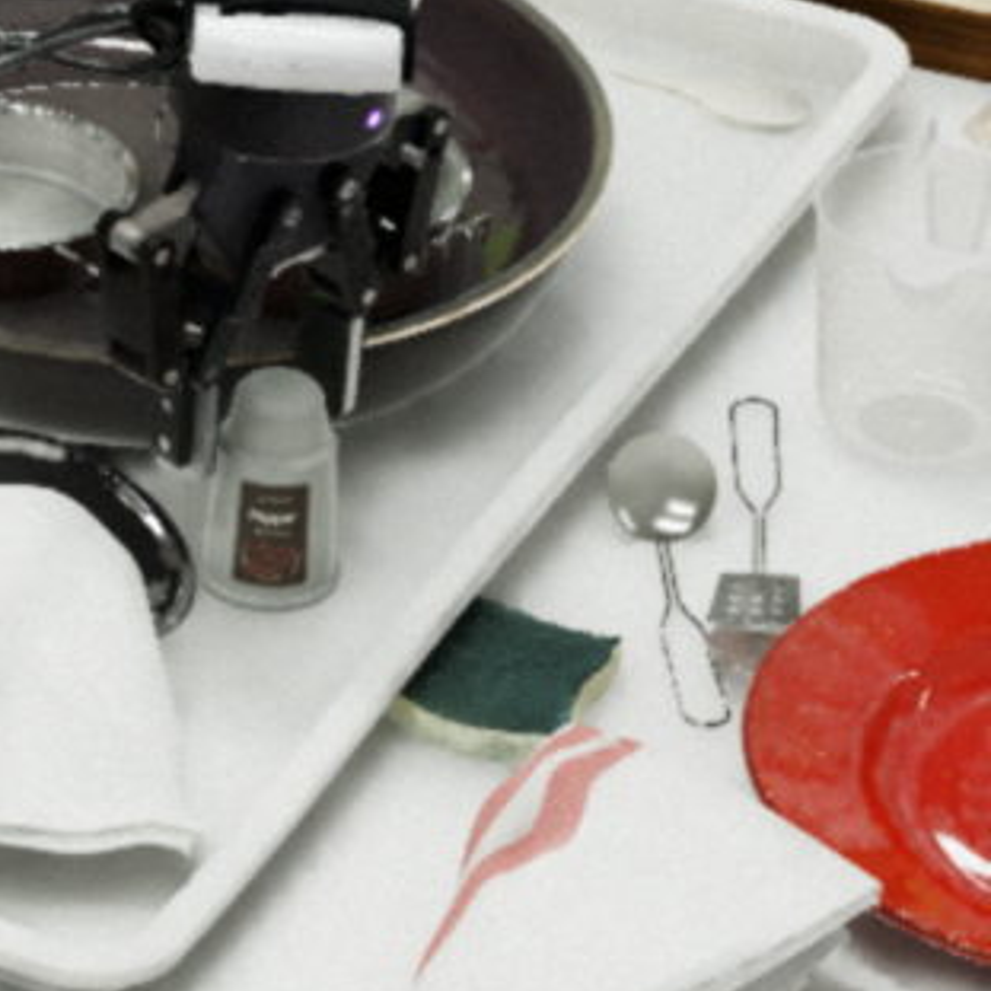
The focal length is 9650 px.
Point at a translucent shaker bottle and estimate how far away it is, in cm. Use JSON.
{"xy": [275, 530], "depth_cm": 306.1}
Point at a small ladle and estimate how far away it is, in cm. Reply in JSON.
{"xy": [683, 482], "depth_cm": 313.2}
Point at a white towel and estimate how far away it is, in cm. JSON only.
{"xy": [638, 865], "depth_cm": 289.9}
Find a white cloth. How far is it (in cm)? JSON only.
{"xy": [36, 693], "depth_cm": 295.9}
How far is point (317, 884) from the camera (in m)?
2.954
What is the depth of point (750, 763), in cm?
297.6
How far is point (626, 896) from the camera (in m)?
2.888
